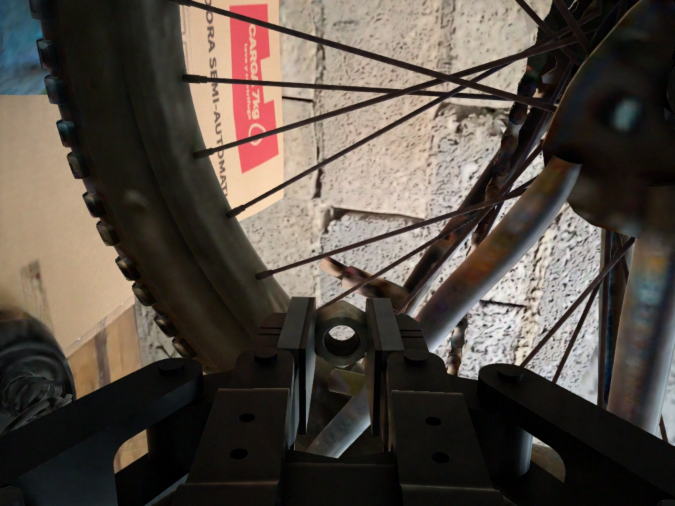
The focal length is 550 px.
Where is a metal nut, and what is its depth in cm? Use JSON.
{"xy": [329, 351], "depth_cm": 15.2}
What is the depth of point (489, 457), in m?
0.109
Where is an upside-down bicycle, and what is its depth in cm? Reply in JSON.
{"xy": [152, 158], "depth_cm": 24.8}
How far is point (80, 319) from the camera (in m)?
0.550
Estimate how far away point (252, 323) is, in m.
0.271
